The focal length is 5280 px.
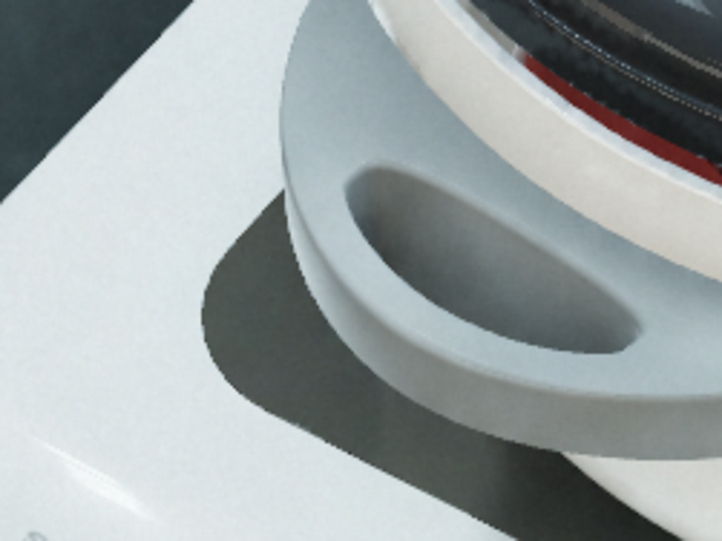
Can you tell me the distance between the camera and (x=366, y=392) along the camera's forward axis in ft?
1.50

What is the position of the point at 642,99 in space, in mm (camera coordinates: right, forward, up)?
(21, 391, 13)

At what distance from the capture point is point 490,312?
414 mm

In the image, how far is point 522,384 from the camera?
39.4cm

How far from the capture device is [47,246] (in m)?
0.47

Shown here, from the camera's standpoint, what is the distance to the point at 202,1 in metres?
0.49

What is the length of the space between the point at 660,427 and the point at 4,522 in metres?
0.08

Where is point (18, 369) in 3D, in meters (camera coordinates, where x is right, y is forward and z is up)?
(-0.030, 0.459, -0.009)

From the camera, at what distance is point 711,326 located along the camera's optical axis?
39.6 cm

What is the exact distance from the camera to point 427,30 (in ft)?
1.35

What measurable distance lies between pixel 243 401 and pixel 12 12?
0.297 feet

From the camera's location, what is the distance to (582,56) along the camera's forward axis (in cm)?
39.3

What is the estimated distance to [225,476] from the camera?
0.45 m

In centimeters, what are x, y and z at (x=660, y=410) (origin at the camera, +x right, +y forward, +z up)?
(2.2, 39.2, -1.0)

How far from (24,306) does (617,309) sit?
81 mm

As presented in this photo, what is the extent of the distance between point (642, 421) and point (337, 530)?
0.06 metres
